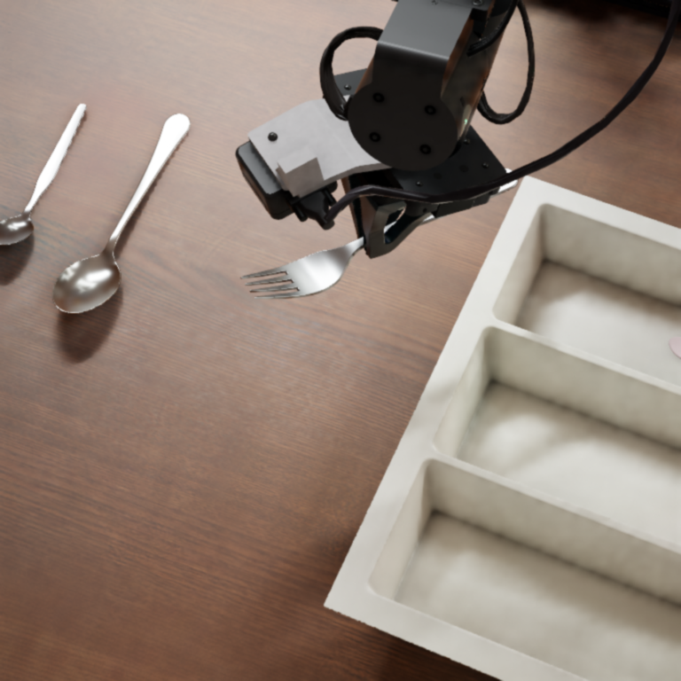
The distance from the camera to the large silver spoon at column 74, row 295 comes out to 47in.
Along the camera's viewing axis, the small silver spoon at column 19, row 224 is 49in out.
In this image, the depth of the silver fork at column 319, row 277 is roughly 42in.
The image puts the spot at column 591, row 220 at a depth of 46in.
The spot at column 89, row 254 is at a depth of 48in.
